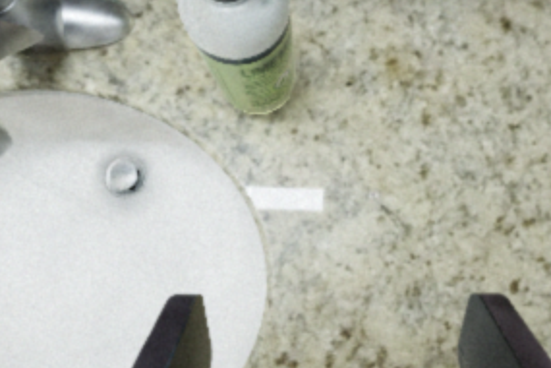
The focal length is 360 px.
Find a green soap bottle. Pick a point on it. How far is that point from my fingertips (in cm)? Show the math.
Where the fingertips would meet: at (334, 313), depth ≈ 8.7 cm
Green soap bottle: at (267, 76), depth ≈ 25.1 cm
Ahead = object depth − fingertip depth = 25.1 − 8.7 = 16.4 cm
Right of the fingertips ≈ -3.6 cm
Down from the fingertips ≈ -12.5 cm
Total distance = √(ahead² + right² + down²) = √(16.4² + (-3.6)² + (-12.5)²) = 20.9 cm
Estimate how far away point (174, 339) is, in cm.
6.4
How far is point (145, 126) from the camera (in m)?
0.462
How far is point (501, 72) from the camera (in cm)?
32.8
